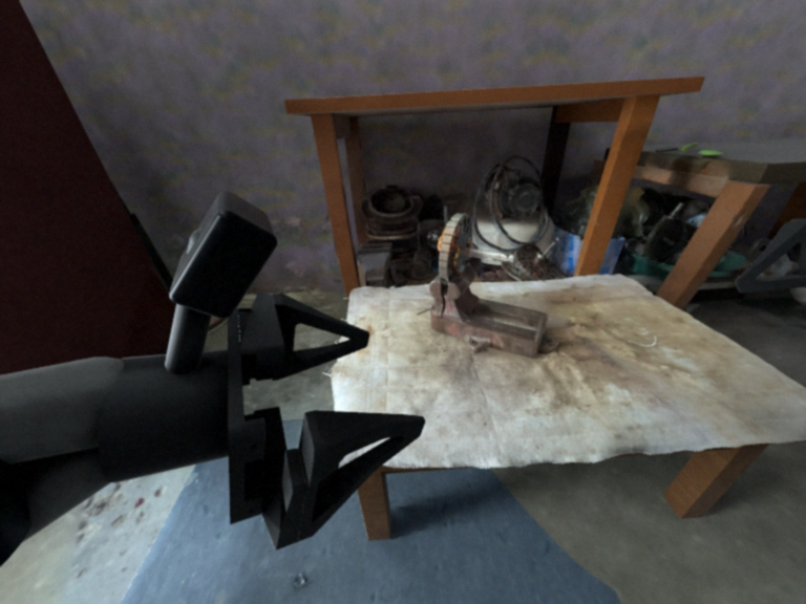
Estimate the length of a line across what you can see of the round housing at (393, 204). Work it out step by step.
Physical span ≈ 24.0 cm
Edges: (361, 204), (421, 204)
Apparent span = 421 - 361 = 60 px
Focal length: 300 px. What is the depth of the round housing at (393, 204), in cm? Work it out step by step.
Depth = focal length × physical span / apparent span = 300 × 24.0 / 60 = 120.0 cm
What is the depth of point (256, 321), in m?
0.19
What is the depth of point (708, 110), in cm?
116.5
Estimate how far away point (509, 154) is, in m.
1.25
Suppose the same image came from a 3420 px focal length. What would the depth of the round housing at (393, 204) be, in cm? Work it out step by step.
Depth = focal length × physical span / apparent span = 3420 × 24.0 / 60 = 1368.0 cm
